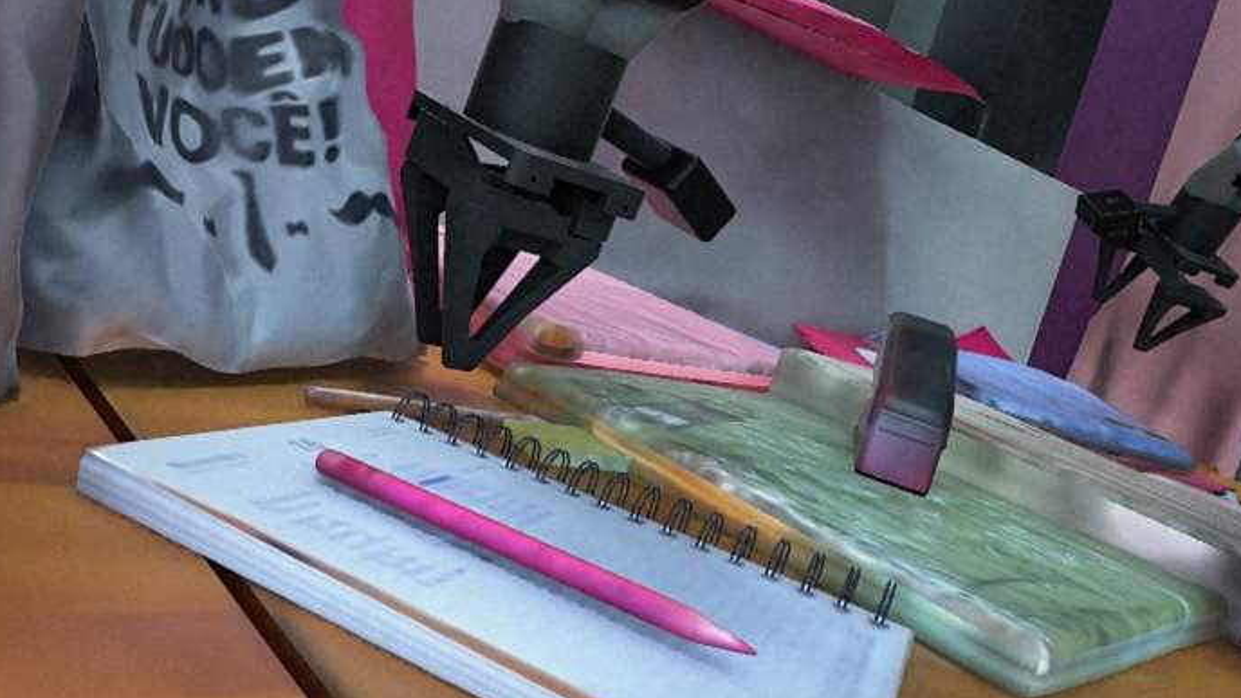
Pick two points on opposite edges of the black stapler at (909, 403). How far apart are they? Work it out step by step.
Real span: about 3.8 cm
Edge pixels: (873, 392), (952, 416)
Apparent span = sqrt((952 - 873)^2 + (416 - 392)^2) = 83 px
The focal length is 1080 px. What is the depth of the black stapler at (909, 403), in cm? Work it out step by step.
Distance from the camera = focal length * real span / apparent span = 1080 * 3.8 / 83 = 49.4 cm
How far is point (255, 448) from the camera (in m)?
0.33
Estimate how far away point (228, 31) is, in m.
0.48
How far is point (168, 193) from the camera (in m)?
0.40
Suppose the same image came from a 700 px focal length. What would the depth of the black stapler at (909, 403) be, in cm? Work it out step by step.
Distance from the camera = focal length * real span / apparent span = 700 * 3.8 / 83 = 32.0 cm
